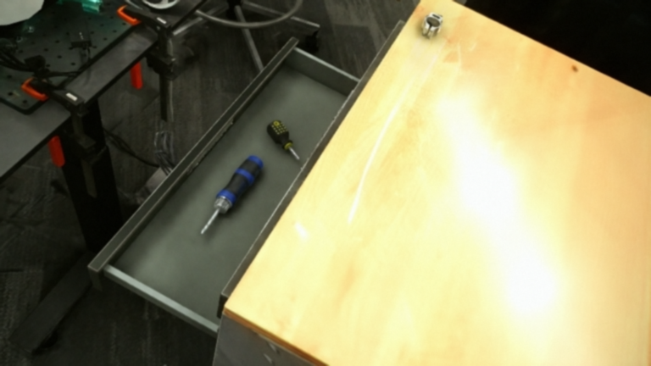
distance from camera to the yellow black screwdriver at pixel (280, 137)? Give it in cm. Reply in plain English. 100 centimeters, roughly.
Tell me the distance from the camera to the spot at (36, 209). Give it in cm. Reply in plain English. Roughly 145 centimeters.
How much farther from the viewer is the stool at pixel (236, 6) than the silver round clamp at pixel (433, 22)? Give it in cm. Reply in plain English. 103 centimeters behind.
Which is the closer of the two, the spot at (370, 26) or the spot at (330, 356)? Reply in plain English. It looks like the spot at (330, 356) is nearer.
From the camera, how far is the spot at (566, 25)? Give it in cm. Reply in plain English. Somewhere near 195 centimeters.
